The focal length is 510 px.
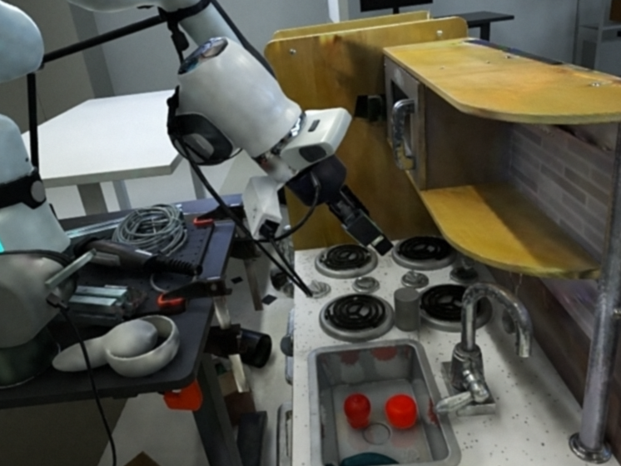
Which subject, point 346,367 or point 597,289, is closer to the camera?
point 597,289

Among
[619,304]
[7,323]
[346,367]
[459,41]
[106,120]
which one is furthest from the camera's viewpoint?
[106,120]

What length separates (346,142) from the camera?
106.1 cm

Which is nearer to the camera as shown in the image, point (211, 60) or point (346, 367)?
point (211, 60)

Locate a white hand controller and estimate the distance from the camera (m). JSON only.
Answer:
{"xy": [139, 341], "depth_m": 0.637}

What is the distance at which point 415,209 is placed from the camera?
44.52 inches

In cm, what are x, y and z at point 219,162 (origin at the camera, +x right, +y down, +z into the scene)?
(-11.5, -9.0, 64.0)

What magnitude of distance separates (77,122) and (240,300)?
3.124 feet

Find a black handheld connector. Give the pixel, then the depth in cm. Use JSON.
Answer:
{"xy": [131, 255], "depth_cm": 82.4}

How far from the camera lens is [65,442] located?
4.815 feet

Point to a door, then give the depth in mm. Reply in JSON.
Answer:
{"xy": [405, 97], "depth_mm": 853}

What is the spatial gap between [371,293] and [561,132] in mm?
482

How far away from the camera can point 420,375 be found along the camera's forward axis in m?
0.787

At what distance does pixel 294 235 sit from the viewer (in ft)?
3.782

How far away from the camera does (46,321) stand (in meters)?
0.609

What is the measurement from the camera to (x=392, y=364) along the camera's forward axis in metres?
0.849

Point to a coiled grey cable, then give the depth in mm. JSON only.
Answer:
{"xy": [163, 234], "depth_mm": 904}

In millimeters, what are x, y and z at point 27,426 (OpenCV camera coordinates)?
(-857, 583, 1539)

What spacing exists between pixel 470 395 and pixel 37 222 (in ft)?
2.305

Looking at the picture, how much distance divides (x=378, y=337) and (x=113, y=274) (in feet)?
1.501

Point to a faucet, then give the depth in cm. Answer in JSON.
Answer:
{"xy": [507, 298], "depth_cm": 60.3}

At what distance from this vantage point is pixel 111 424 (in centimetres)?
151.0
